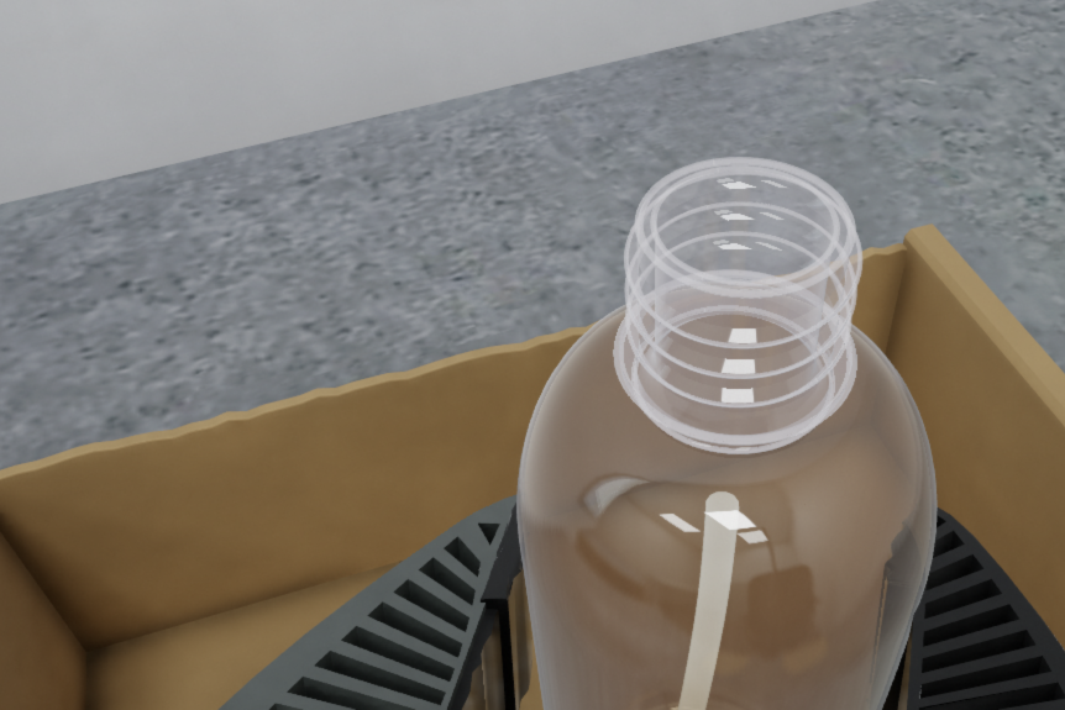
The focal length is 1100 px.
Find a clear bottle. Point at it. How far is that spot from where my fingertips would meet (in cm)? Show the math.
Where the fingertips would meet: pixel (670, 512), depth ≈ 11.8 cm
Clear bottle: pixel (741, 494), depth ≈ 8.1 cm
Forward = object depth - fingertip depth = 8.1 - 11.8 = -3.7 cm
Right of the fingertips ≈ 0.4 cm
Down from the fingertips ≈ -0.7 cm
Total distance = sqrt(forward^2 + right^2 + down^2) = sqrt((-3.7)^2 + 0.4^2 + (-0.7)^2) = 3.8 cm
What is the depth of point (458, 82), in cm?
29.1
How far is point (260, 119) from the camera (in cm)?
27.6
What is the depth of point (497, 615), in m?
0.095
